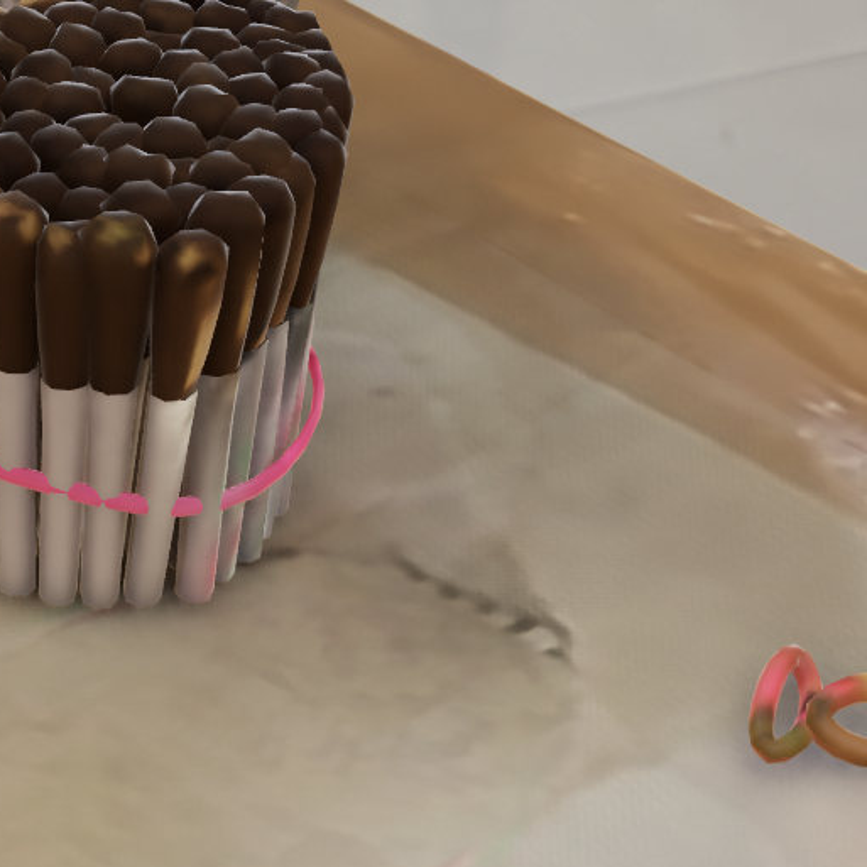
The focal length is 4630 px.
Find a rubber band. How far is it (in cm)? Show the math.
Pixel: (840, 741)
Edges: (752, 702), (849, 706)
Size in pixels = √((849 − 752)² + (706 − 702)²) = 97 px
True size ≈ 1.1 cm
Distance from the camera = focal length × true size ÷ size in pixels = 4630 × 1.1 ÷ 97 = 52.5 cm
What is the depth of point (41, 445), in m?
0.555
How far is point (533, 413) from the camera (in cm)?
59.9
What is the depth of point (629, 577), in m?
0.571
